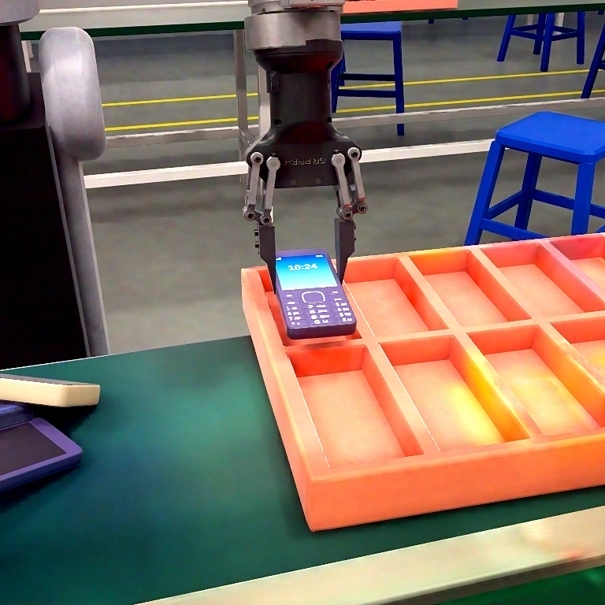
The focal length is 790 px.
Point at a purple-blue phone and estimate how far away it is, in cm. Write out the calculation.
Pixel: (303, 281)
Endpoints: (276, 296), (344, 290)
Apparent size = √((344 − 276)² + (296 − 290)²) = 68 px
Real size ≈ 5.6 cm
Depth = focal length × real size ÷ apparent size = 790 × 5.6 ÷ 68 = 65.1 cm
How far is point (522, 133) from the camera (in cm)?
219.1
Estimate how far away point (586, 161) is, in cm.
206.3
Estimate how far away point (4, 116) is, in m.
0.800
